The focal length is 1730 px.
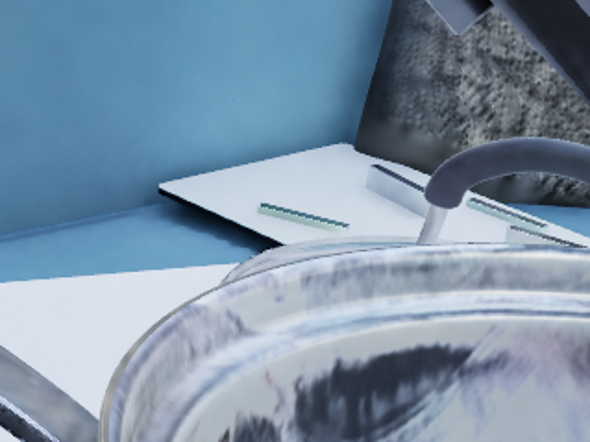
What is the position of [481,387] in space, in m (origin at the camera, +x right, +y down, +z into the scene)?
(0.029, 0.026, 0.274)

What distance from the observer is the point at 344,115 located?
1.29 meters

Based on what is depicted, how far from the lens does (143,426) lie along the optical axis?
20.8cm

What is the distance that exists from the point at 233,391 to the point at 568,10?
6.14 inches

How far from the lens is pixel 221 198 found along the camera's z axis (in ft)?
3.66

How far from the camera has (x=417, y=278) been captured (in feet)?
0.87

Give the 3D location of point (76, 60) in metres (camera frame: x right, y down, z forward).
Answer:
(-0.133, -0.098, 1.052)

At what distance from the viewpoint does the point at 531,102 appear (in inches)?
48.63

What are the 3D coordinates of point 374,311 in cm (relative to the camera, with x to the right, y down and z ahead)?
(1.2, 1.4, 26.0)

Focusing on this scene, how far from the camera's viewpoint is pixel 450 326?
0.27 metres

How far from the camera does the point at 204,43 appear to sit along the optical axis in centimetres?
114.3

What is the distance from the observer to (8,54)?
1.01m

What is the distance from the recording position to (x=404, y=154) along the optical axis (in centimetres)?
123.5

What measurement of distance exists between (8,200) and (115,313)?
1.830 ft
